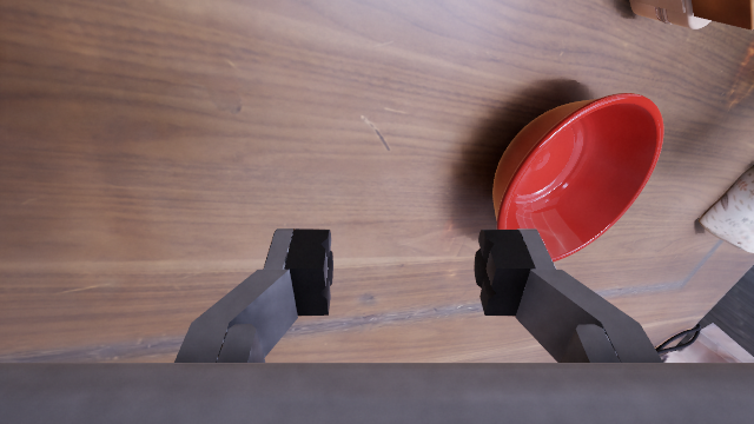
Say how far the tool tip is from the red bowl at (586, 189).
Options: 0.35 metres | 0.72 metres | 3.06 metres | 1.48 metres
0.35 metres
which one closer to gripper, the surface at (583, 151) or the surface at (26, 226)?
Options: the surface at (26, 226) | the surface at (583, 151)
the surface at (26, 226)
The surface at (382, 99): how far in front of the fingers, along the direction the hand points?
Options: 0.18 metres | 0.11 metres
0.18 metres
